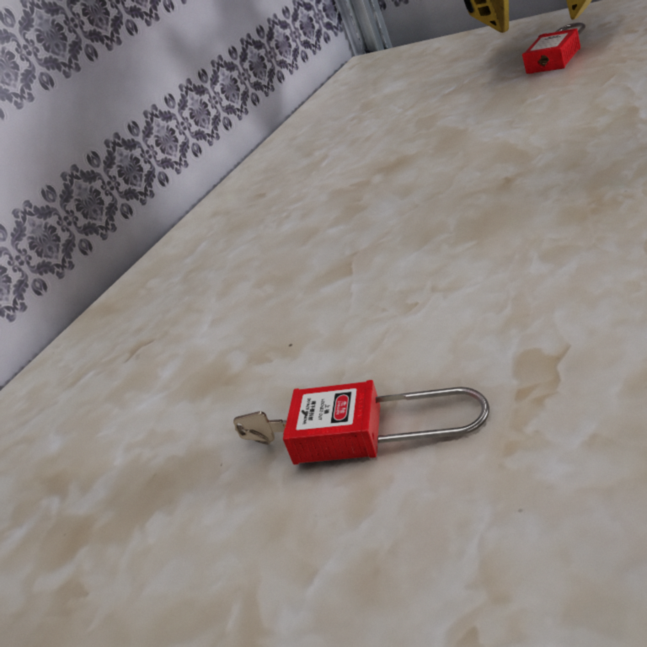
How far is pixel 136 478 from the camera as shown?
16.73 inches

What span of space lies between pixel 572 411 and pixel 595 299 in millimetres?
86

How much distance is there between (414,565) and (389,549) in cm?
1.5

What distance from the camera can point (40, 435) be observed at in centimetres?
50.4

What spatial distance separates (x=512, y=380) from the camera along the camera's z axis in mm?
373

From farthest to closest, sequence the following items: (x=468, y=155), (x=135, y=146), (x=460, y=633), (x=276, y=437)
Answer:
(x=135, y=146) > (x=468, y=155) > (x=276, y=437) > (x=460, y=633)

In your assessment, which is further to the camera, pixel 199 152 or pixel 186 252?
pixel 199 152

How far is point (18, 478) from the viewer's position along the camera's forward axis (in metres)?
0.472

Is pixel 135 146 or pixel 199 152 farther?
pixel 199 152

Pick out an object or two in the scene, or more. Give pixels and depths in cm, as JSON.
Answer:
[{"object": "red padlock", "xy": [546, 53], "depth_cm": 67.0}, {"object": "key", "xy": [264, 430], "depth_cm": 38.8}]

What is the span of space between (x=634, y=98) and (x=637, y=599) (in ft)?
1.440

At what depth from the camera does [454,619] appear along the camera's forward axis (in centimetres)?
28.1

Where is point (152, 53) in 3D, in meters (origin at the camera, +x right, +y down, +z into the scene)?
(-0.171, -0.269, 0.713)

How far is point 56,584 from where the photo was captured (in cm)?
37.9

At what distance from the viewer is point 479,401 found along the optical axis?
36.3 cm

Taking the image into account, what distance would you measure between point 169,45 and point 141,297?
284 millimetres

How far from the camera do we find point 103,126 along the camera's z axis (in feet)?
2.191

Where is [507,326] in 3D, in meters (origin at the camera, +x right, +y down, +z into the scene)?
(0.105, 0.002, 0.408)
